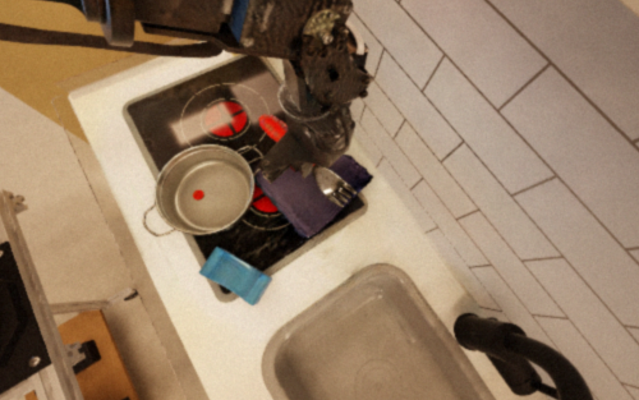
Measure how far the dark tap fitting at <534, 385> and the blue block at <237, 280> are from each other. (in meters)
0.282
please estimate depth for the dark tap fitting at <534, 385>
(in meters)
0.231
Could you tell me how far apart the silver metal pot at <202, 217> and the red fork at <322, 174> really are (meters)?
0.144
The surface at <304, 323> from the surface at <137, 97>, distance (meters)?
0.341
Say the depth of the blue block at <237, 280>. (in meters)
0.281
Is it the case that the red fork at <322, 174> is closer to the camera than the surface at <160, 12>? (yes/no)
No
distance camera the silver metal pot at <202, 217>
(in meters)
0.314
